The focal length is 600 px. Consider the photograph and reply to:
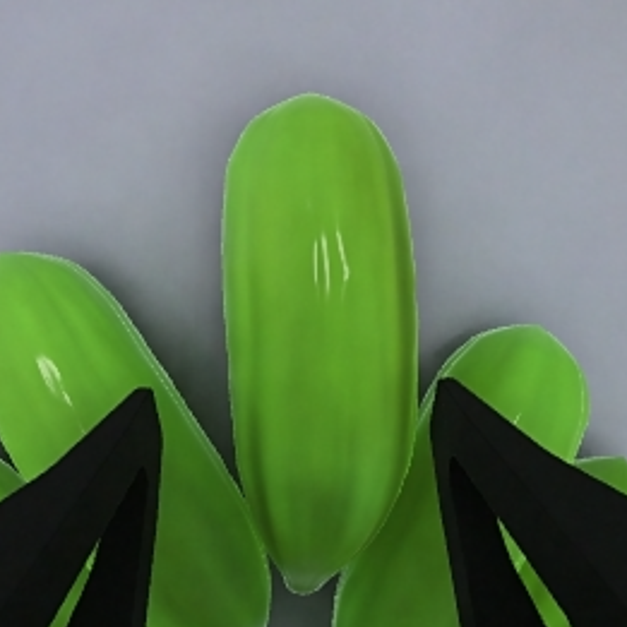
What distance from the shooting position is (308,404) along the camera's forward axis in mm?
129

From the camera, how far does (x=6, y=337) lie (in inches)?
4.67

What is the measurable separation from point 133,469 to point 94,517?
1.8 centimetres

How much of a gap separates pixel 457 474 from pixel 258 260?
6.2 cm

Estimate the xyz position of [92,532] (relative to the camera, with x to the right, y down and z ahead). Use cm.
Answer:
(-2.8, 3.0, 7.2)

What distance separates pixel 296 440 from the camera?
5.15 inches

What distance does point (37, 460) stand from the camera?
121 millimetres

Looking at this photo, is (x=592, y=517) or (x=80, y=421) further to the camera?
(x=80, y=421)

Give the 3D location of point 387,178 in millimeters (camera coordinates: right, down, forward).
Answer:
(17, -31, 134)

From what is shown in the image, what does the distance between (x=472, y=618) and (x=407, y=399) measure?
5.8 centimetres

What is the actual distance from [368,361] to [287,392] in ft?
0.062

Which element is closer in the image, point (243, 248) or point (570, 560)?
point (570, 560)

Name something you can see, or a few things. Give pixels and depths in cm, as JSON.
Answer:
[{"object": "green elongated vegetable", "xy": [337, 181], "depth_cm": 12.6}]

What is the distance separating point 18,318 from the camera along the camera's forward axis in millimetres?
120

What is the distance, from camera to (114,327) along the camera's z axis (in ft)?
0.438

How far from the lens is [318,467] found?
0.429ft

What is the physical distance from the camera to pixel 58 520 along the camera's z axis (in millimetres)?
63
